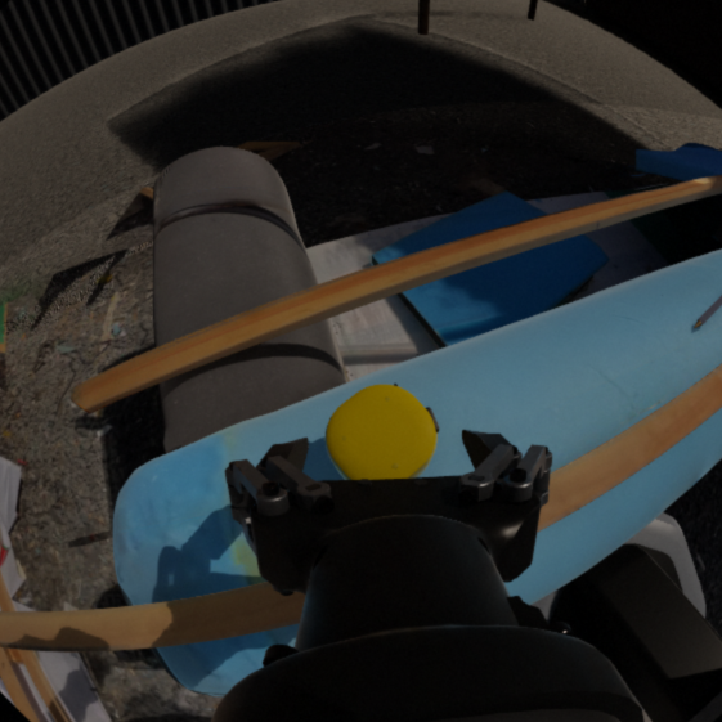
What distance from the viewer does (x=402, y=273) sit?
1.523 feet

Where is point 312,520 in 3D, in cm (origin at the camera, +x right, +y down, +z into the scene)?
(-1.4, 4.7, 10.9)

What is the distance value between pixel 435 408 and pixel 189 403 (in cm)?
33.0

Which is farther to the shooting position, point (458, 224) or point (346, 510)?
point (458, 224)

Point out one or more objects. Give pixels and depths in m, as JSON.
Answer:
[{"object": "white sheets", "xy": [7, 475], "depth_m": 0.943}, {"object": "long wooden plank", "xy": [206, 626], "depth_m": 0.181}, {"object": "yellow tape measure", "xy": [398, 447], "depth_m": 0.211}]

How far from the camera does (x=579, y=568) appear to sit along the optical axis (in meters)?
0.23

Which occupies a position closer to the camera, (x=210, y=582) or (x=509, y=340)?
(x=210, y=582)

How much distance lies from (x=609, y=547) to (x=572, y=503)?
0.309 ft

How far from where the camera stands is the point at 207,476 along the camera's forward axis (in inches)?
10.38

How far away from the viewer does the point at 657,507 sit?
24.5cm

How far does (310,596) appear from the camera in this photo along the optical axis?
73 mm

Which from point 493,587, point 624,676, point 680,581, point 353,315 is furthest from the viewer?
point 353,315

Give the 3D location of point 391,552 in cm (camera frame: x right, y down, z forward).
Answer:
(0.6, 3.8, 7.2)

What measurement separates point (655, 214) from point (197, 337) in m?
1.65

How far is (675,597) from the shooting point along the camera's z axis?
0.40 m

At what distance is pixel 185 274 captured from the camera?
563 millimetres

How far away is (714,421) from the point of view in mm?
254

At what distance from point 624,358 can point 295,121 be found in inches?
78.01
